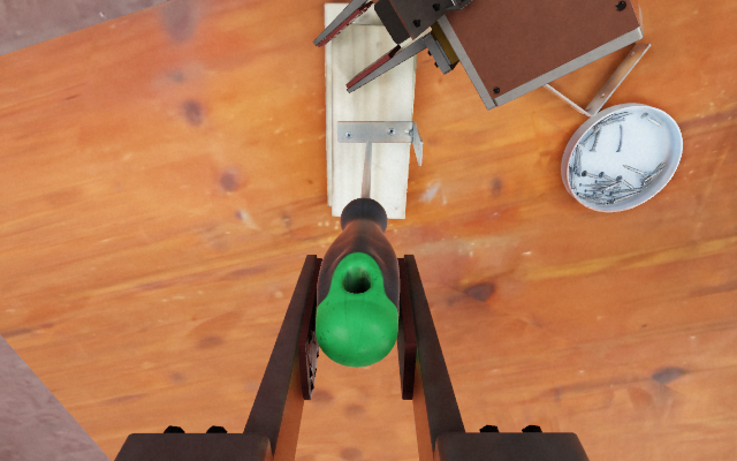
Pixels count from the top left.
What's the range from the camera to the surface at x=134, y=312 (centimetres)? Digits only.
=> 45.8
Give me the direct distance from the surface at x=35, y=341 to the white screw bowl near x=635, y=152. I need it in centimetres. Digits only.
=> 68.5
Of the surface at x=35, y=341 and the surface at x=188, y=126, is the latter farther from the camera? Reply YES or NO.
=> NO
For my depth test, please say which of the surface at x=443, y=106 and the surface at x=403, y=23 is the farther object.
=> surface at x=443, y=106
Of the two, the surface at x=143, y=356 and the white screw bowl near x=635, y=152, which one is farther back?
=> surface at x=143, y=356
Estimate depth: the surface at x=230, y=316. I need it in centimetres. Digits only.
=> 45.6
